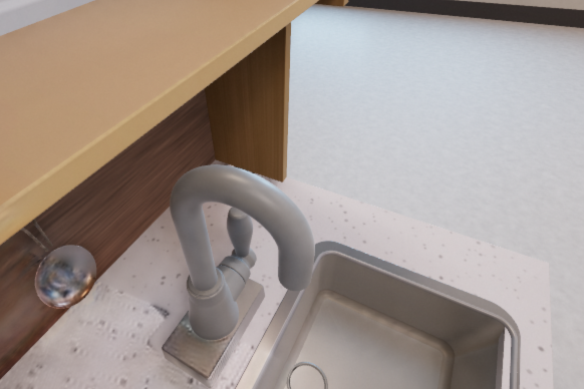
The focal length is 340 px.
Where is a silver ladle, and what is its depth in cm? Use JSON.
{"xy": [73, 281], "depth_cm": 30.5}
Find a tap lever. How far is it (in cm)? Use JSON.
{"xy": [236, 221], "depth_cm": 26.7}
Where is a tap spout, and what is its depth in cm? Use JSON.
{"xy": [183, 211], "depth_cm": 18.9}
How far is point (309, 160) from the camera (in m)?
1.405
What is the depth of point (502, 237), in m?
1.074
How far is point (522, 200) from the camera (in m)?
1.178
